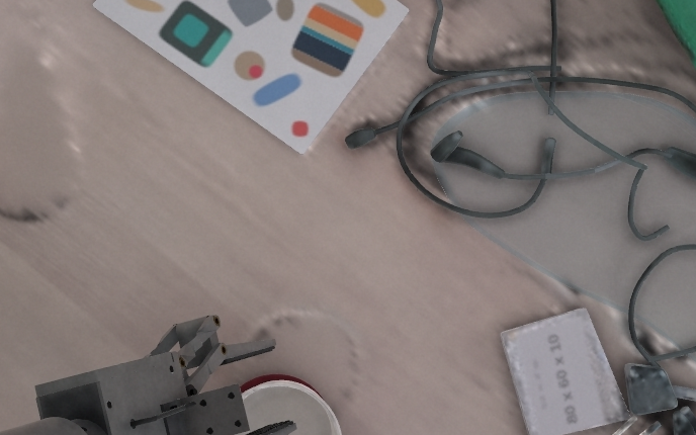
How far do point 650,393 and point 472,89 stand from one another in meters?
0.276

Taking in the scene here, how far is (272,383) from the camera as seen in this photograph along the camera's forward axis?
80.5 cm

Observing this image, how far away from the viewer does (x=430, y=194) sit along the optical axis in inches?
36.59

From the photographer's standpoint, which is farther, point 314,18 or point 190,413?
point 314,18

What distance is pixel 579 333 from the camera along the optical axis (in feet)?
3.010

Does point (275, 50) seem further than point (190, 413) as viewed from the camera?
Yes

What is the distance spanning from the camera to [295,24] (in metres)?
0.941

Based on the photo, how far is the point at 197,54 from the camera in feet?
3.070

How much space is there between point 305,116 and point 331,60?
5.0cm

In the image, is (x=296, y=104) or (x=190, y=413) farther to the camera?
(x=296, y=104)

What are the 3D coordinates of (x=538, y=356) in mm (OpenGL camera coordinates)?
(148, -108, -915)

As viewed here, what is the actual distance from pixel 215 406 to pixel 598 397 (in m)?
0.364

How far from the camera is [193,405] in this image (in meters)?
0.668

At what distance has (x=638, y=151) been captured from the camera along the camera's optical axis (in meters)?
0.940

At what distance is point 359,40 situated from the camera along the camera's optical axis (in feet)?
3.092

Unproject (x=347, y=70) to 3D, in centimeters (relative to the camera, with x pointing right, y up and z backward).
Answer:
(0.0, 11.7, -94.0)

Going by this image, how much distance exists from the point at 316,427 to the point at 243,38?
30.8 centimetres
